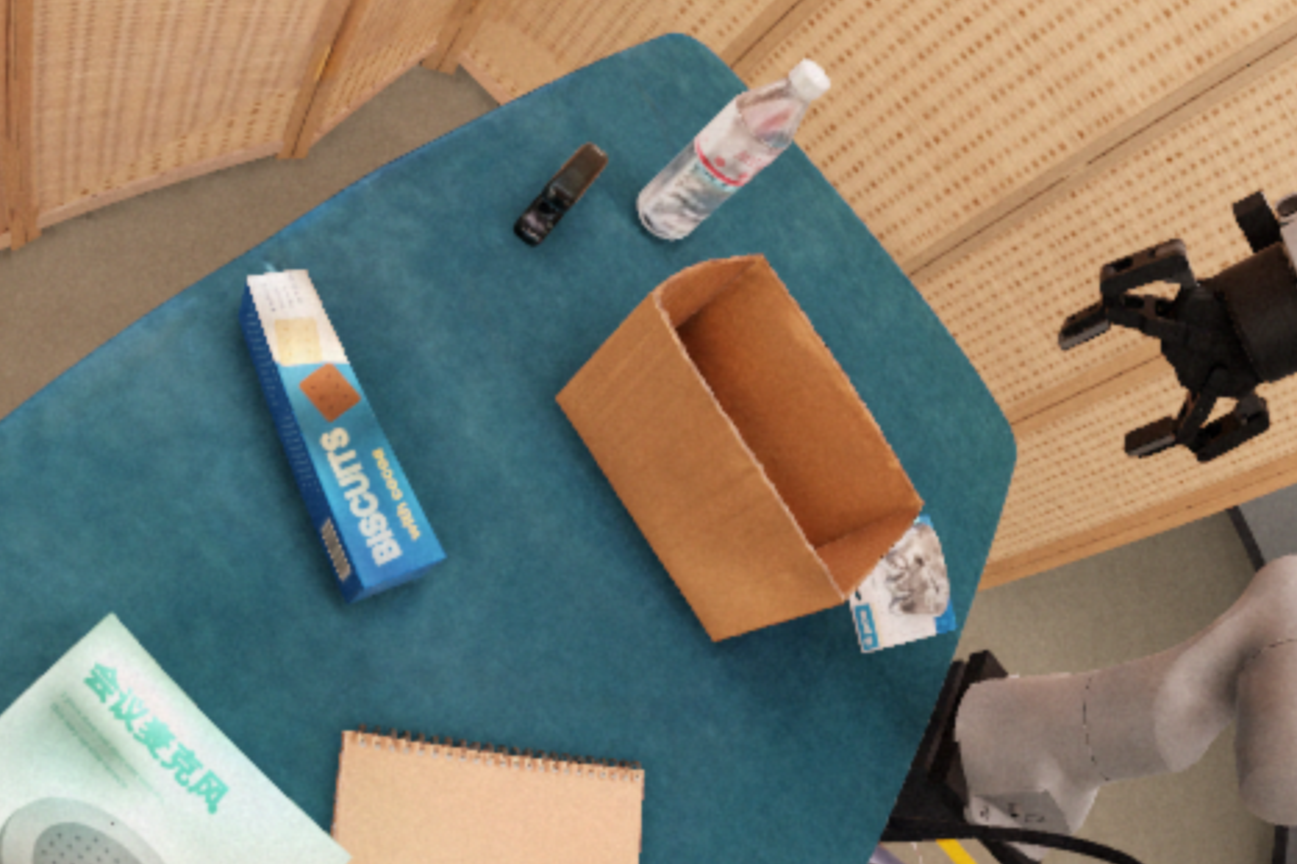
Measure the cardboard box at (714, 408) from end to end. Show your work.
Actual size ~ 24.1 cm
Endpoints: (643, 300), (841, 602)
Size in pixels = sqrt((841 - 643)**2 + (602 - 300)**2) = 361 px
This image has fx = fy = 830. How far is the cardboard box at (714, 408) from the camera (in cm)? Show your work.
Distance from the camera = focal length * actual size / size in pixels = 830 * 24.1 / 361 = 55.4 cm
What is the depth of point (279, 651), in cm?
46.6
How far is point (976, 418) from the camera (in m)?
1.00
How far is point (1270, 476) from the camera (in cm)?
144.4
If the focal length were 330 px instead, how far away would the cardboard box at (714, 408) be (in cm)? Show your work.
Distance from the camera = focal length * actual size / size in pixels = 330 * 24.1 / 361 = 22.0 cm
